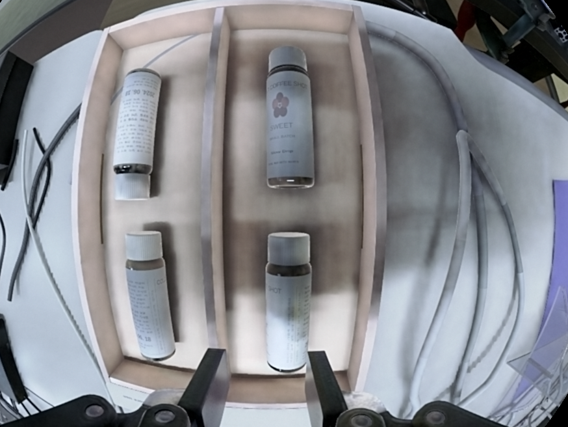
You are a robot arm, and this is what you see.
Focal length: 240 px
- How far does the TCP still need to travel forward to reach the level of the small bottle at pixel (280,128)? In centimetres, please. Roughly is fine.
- 2 cm
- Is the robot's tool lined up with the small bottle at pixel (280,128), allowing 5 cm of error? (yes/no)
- no
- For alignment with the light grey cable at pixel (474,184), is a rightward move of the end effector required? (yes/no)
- yes
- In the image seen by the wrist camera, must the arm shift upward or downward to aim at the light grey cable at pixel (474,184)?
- up
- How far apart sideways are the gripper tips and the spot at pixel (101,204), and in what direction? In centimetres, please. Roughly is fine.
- 11 cm to the left
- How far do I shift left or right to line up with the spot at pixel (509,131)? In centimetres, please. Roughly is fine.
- 23 cm to the right
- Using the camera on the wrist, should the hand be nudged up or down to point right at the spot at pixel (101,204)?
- up
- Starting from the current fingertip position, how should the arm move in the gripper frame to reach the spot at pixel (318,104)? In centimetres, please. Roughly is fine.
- 3 cm to the right; 13 cm up; 4 cm forward
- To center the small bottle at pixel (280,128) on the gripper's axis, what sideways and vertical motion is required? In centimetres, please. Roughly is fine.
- 1 cm to the right; 10 cm up
